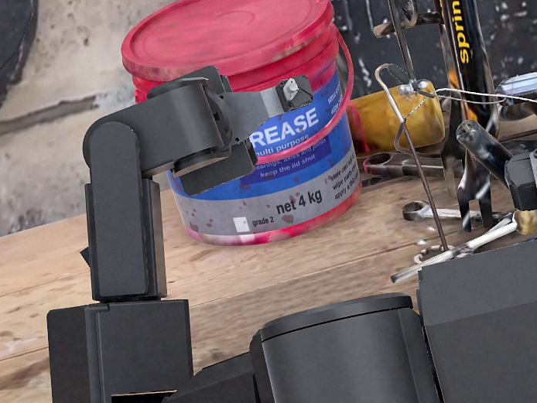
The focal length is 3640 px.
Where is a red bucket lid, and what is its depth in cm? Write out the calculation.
Pixel: (234, 38)
Edge pixels: (122, 56), (331, 4)
Size in pixels = sqrt((331 - 122)^2 + (56 - 4)^2) = 215 px
Physical size: about 20.7 cm
Depth = focal length * physical size / size in pixels = 3640 * 20.7 / 215 = 350.5 cm
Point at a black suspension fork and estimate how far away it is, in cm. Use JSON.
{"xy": [465, 47], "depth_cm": 332.7}
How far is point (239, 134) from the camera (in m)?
3.211
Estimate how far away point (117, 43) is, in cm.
375.4
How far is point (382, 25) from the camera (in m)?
3.326
